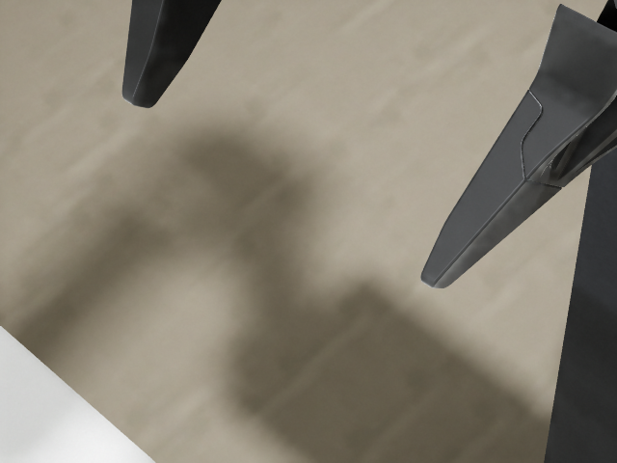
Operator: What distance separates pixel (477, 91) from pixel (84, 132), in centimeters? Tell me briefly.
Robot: Close to 40 centimetres.
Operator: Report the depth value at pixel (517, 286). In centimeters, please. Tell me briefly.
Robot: I'd estimate 165 centimetres.
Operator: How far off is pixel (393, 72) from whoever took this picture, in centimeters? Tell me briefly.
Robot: 180 centimetres.
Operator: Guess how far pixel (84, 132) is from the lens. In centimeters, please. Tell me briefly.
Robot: Approximately 178 centimetres.
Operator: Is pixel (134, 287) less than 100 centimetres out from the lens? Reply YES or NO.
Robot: NO
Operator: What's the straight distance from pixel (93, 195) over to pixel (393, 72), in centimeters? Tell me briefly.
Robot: Somewhere around 33 centimetres.
